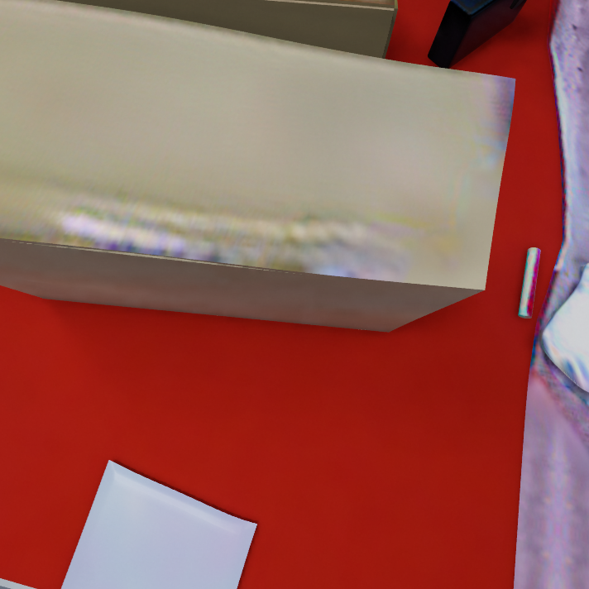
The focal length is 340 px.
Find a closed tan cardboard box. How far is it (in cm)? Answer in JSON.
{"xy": [100, 147], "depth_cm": 17.0}
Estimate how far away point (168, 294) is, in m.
0.238
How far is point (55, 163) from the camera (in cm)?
16.5
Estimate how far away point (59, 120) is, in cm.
17.3
